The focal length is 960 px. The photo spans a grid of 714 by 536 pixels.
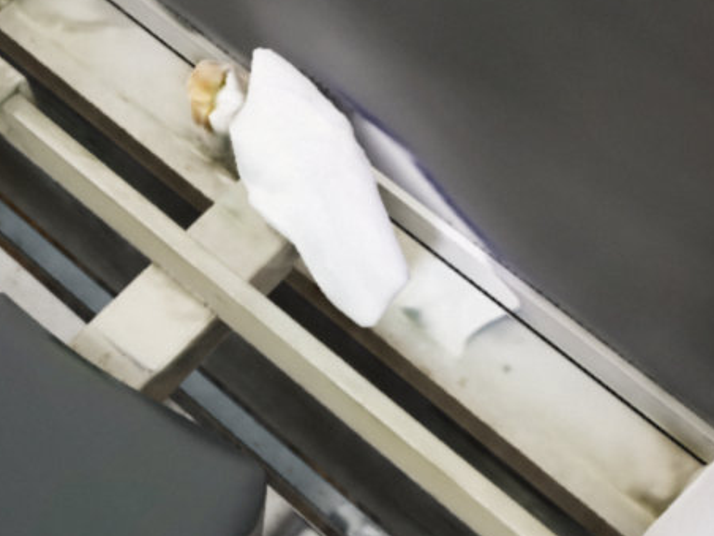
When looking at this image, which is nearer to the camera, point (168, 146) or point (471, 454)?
point (168, 146)

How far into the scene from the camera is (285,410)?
3.455 ft

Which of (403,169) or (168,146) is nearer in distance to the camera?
(403,169)

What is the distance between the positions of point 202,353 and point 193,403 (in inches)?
8.83

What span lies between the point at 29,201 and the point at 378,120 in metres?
0.863

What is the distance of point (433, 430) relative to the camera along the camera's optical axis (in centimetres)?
72.5

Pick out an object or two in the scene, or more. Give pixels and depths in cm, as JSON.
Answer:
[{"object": "rail", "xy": [5, 89], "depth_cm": 41.5}, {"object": "white rag", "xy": [296, 138], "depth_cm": 41.9}]

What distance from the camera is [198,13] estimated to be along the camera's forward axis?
48.3cm

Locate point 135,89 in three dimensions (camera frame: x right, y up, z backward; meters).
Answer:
(-0.114, 0.092, -0.500)

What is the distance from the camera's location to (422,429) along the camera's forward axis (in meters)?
0.368

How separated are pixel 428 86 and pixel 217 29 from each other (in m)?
0.144

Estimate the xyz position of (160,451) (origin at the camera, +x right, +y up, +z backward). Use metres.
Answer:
(-0.076, -0.071, -0.373)

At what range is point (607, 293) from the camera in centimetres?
40.6

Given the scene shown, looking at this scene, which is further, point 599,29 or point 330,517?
point 330,517

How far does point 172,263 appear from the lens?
16.22 inches

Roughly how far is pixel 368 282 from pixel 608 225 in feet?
0.325

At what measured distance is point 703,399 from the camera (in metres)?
0.414

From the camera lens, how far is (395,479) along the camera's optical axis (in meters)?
0.932
